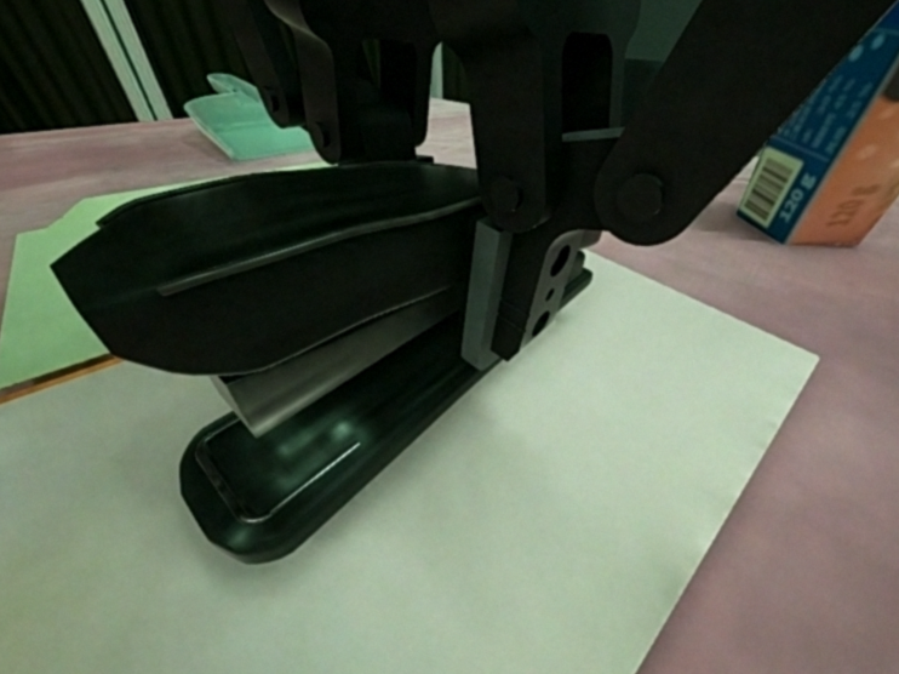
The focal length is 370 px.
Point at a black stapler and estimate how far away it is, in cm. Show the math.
Pixel: (361, 340)
Edge pixels: (239, 175), (399, 455)
Apparent size = √((399 - 239)² + (455 - 175)²) = 322 px
Actual size ≈ 5.6 cm
Depth = focal length · actual size / apparent size = 370 · 5.6 / 322 = 6.4 cm
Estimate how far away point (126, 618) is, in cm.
6.7
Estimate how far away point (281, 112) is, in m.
0.083
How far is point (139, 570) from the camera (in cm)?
7.2
